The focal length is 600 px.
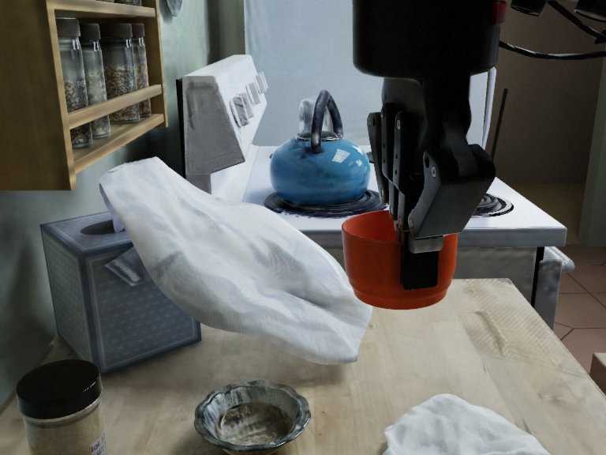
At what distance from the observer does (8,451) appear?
1.538ft

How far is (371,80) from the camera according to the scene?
1.84 meters

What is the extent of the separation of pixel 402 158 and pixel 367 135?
161.4 cm

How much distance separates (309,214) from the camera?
1043mm

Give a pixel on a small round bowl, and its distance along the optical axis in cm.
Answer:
(272,423), 49.1 cm

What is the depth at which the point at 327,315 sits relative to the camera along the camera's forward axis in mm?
574

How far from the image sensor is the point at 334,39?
1.81 metres

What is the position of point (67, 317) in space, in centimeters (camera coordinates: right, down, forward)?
(-23.6, 9.1, 59.9)

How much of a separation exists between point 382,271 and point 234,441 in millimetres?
209

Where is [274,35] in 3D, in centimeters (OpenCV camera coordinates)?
(-8.4, -57.7, 180.0)

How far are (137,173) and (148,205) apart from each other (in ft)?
0.12

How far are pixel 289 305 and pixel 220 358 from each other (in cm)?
9.7

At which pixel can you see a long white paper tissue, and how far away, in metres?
(238,253), 0.574 metres

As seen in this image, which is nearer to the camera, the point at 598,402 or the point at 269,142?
the point at 598,402

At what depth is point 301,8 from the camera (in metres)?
1.78

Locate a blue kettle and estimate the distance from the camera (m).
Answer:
(324, 160), 1.050 m

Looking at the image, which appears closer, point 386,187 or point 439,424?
point 386,187

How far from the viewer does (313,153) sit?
1.06 meters

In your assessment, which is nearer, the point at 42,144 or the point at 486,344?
the point at 42,144

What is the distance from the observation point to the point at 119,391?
0.55 m
